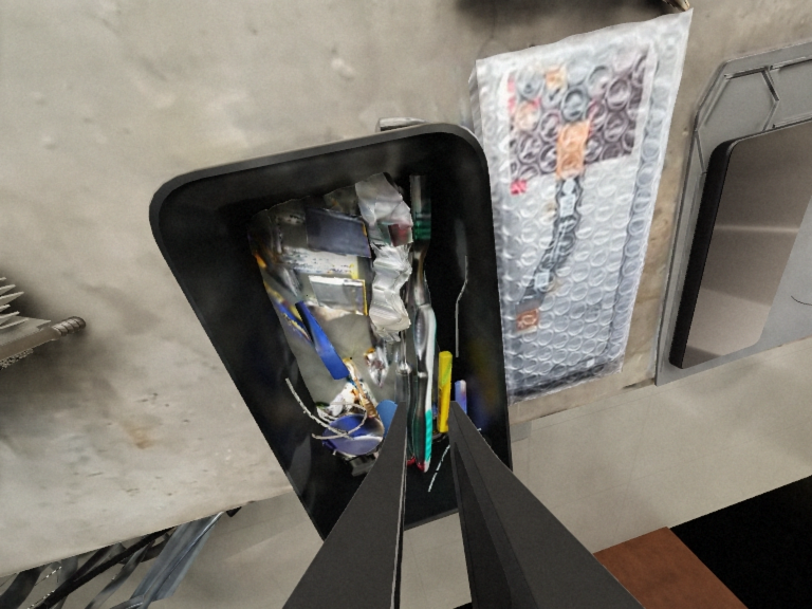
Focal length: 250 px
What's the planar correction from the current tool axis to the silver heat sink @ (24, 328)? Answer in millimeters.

171mm to the left, 34mm up

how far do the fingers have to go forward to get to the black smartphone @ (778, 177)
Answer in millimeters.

98mm

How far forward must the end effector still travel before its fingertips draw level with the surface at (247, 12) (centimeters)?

6.4cm

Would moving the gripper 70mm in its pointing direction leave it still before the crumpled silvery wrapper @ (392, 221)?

no

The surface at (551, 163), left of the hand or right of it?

right

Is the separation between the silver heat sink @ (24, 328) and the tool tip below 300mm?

yes

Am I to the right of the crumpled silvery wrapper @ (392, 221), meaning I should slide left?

yes

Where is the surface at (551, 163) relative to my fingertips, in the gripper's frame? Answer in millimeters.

56mm to the right, 96mm up, 55mm forward

